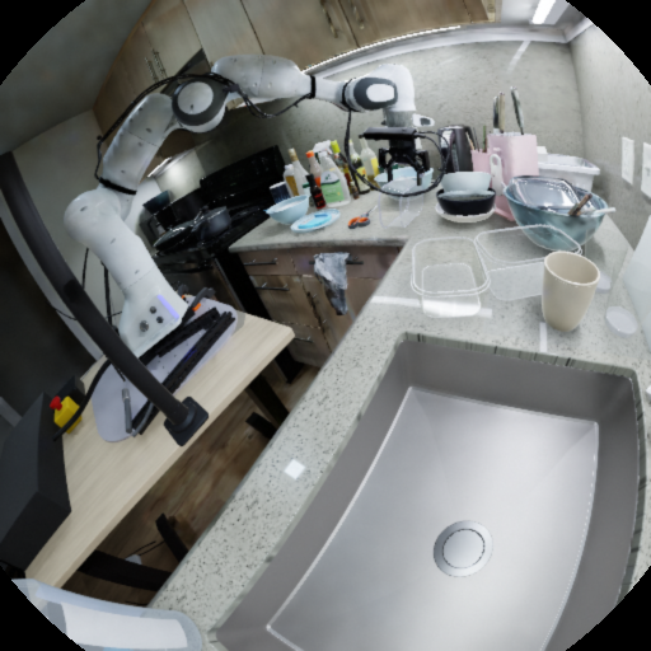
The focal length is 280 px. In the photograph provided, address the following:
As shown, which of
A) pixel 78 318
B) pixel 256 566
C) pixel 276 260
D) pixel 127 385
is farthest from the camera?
pixel 276 260

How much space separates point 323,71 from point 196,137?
1.08 meters

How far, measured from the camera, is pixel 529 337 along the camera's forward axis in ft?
1.10

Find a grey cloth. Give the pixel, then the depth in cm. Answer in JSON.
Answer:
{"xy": [337, 282], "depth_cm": 88.0}

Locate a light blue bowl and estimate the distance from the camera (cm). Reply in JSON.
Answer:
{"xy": [286, 214], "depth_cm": 99.7}

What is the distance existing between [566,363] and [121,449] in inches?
30.51

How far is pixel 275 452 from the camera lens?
1.102ft

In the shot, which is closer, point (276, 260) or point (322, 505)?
point (322, 505)

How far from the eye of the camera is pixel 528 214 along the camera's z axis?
1.387ft

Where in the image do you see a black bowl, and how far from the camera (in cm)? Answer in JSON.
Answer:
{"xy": [457, 207], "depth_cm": 60.3}

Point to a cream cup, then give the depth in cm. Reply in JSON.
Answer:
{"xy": [566, 296], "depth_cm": 27.2}

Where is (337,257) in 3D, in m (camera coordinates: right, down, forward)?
(0.037, -0.210, 0.844)

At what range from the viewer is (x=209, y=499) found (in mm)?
1144

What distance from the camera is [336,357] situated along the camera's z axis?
435 millimetres

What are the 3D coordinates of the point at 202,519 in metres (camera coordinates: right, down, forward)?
(-0.609, 0.963, 1.056)

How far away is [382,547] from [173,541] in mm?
1166

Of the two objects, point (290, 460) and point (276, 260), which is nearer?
point (290, 460)

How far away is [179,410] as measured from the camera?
0.41 m

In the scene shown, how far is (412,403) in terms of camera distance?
1.619 feet

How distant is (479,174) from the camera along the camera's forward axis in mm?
546

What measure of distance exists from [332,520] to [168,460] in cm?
27.9
